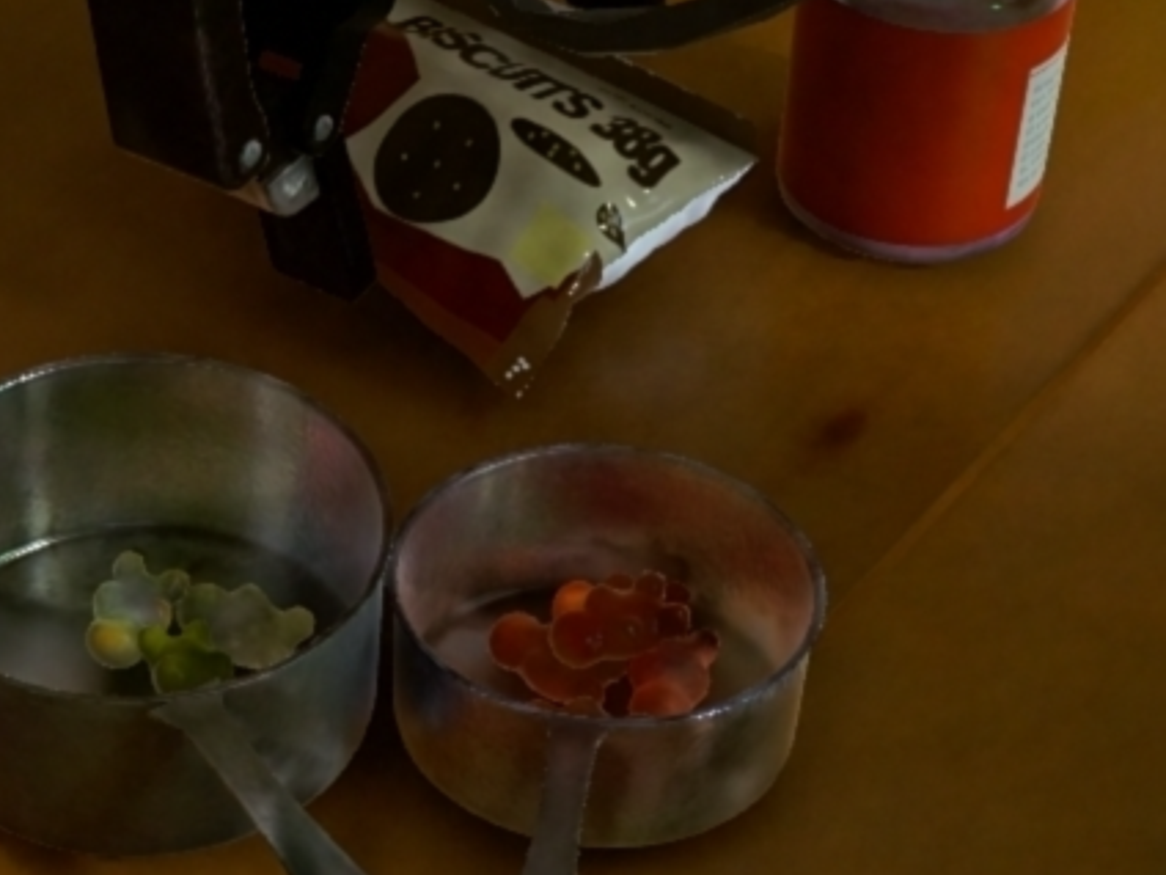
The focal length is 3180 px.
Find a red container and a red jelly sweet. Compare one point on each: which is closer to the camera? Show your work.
Red container: pixel (977, 50), depth: about 60.2 cm
Red jelly sweet: pixel (620, 614), depth: about 53.0 cm
Comparison: 53.0 < 60.2
Closer to the camera: red jelly sweet
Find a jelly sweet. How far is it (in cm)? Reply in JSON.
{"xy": [125, 595], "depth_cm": 54.7}
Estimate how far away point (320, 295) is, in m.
0.632
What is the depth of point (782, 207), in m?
0.654
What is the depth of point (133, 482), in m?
0.569
